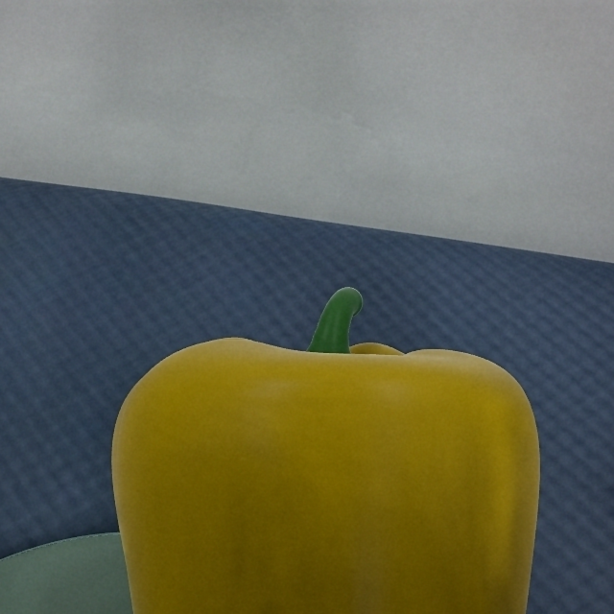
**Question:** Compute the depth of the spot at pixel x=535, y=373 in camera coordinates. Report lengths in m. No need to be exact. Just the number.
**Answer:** 0.20

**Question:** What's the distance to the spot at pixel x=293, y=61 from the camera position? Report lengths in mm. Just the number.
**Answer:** 313

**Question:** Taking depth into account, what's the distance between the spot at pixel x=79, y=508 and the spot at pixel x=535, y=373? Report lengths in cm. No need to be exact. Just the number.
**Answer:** 15

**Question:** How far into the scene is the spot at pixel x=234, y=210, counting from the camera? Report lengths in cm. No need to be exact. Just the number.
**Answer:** 23

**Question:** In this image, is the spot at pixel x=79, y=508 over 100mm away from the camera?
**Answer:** yes

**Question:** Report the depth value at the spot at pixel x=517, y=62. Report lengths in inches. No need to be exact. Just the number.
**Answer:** 12

